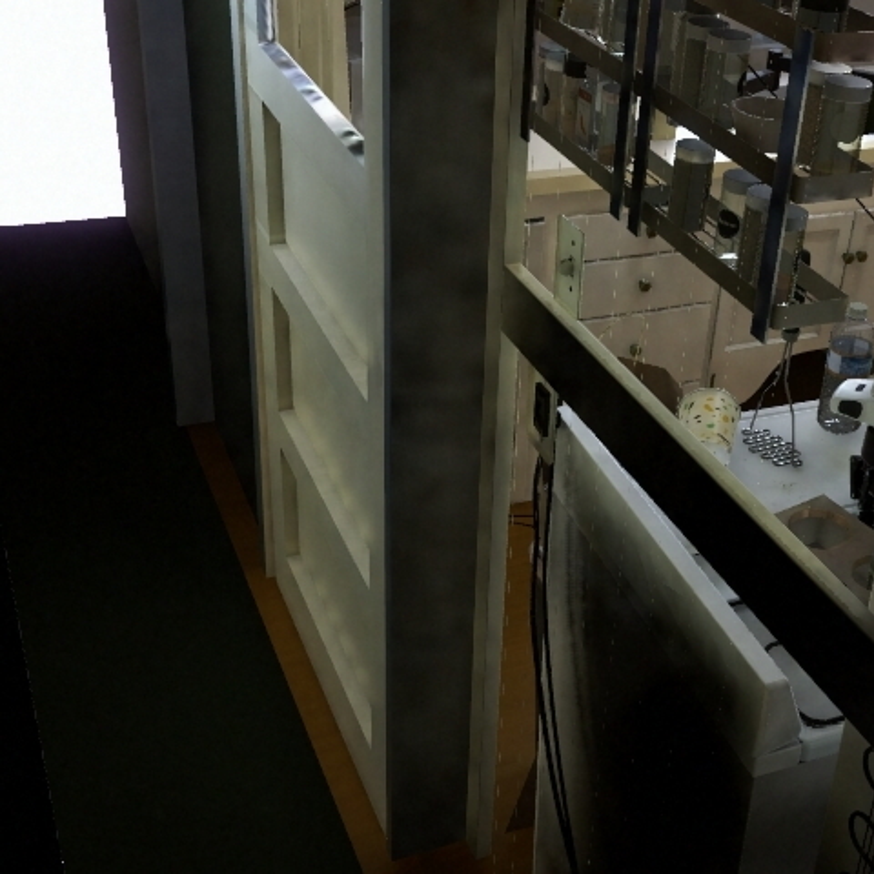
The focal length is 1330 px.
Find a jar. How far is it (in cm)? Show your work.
Location: (836, 133)
Edge pixels: (833, 174), (849, 74)
Apparent span = sqrt((849 - 833)^2 + (174 - 74)^2) = 101 px
True span ≈ 8.7 cm
Distance from the camera = focal length * true span / apparent span = 1330 * 8.7 / 101 = 114.6 cm
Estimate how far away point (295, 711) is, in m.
2.815
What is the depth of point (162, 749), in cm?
269.2
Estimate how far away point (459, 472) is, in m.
2.035
